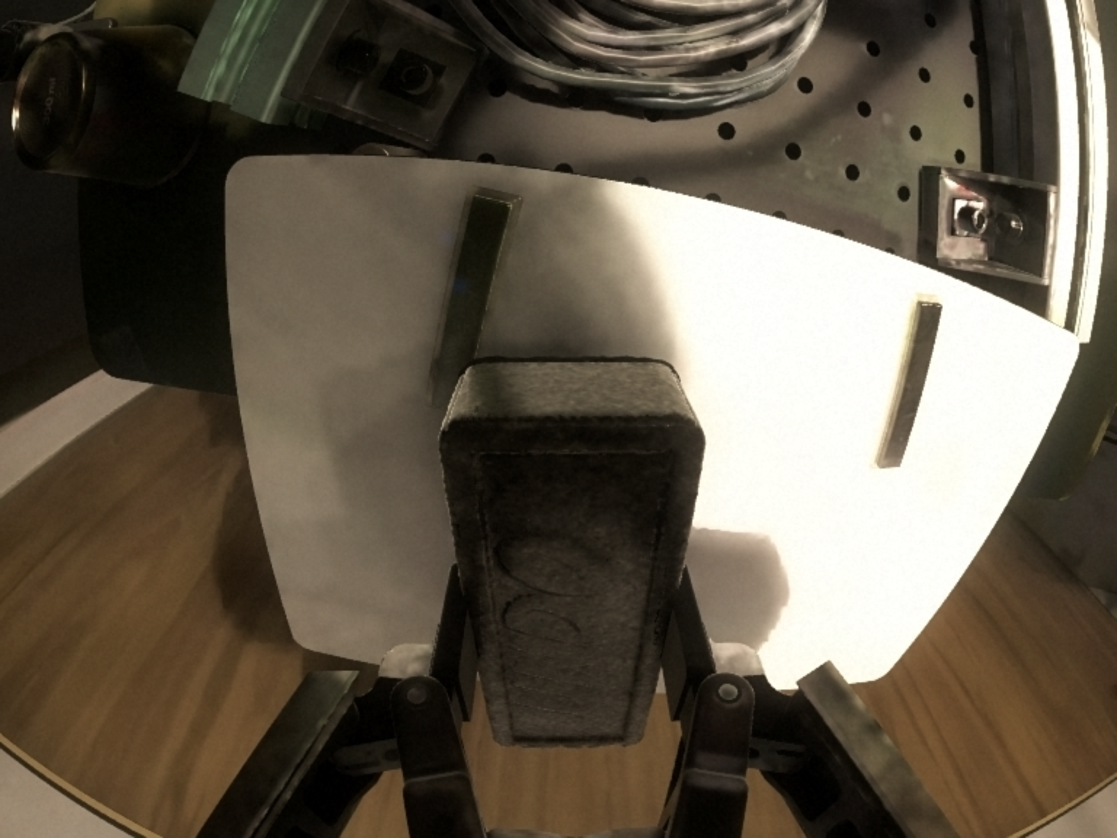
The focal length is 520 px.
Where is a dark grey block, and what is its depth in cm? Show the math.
Location: (560, 505)
Opposite edges: (455, 552), (686, 552)
Size in pixels = 686 - 455 = 231 px
Actual size ≈ 4.9 cm
Depth = focal length · actual size / size in pixels = 520 · 4.9 / 231 = 11.0 cm
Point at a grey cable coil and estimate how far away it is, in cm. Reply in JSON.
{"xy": [633, 92], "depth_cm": 13.6}
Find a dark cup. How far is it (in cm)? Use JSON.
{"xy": [79, 93], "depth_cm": 8.8}
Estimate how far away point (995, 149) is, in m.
0.14
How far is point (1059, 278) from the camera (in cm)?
12.7
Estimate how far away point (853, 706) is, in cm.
8.0
